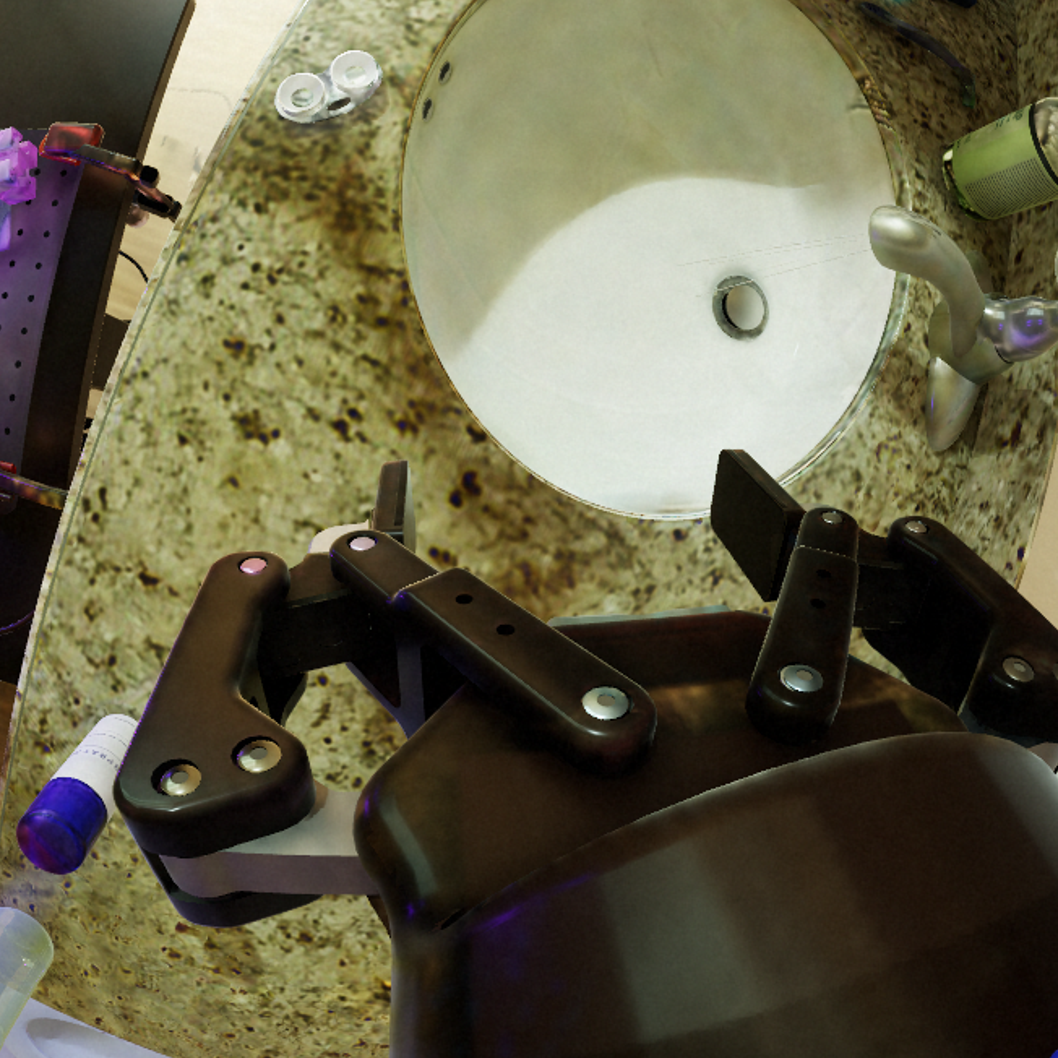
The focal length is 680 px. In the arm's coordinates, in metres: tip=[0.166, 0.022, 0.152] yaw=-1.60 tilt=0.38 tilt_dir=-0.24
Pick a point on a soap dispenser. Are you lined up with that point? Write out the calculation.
Soap dispenser: at (1039, 137)
Spot straight below the gripper: (468, 458)
Offset right in the picture ≈ 0.372 m
Offset up in the picture ≈ 0.203 m
Picture right, in the arm's axes = (cos(yaw), sin(yaw)) = (cos(-1.60), sin(-1.60)) = (-0.029, -1.000)
Picture up, in the arm's axes = (-sin(yaw), cos(yaw)) = (1.000, -0.029)
Move = offset right × picture right + offset up × picture up = 0.372 × (-0.029, -1.000) + 0.203 × (1.000, -0.029) = (0.192, -0.378) m
Goal = tip + move = (0.166, 0.022) + (0.192, -0.378) = (0.358, -0.356) m
Length of the move = √(0.192² + (-0.378)²) = 0.424 m
Lined up (within 0.02 m)? 0.424 ≥ 0.02, so no
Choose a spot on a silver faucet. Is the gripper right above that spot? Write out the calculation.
Silver faucet: at (919, 244)
Spot straight below the gripper: (468, 458)
Offset right in the picture ≈ 0.254 m
Offset up in the picture ≈ 0.116 m
Picture right, in the arm's axes = (cos(yaw), sin(yaw)) = (cos(-1.60), sin(-1.60)) = (-0.029, -1.000)
Picture up, in the arm's axes = (-sin(yaw), cos(yaw)) = (1.000, -0.029)
Move = offset right × picture right + offset up × picture up = 0.254 × (-0.029, -1.000) + 0.116 × (1.000, -0.029) = (0.109, -0.257) m
Goal = tip + move = (0.166, 0.022) + (0.109, -0.257) = (0.275, -0.235) m
Length of the move = √(0.109² + (-0.257)²) = 0.279 m
Lined up (within 0.02 m)? 0.279 ≥ 0.02, so no
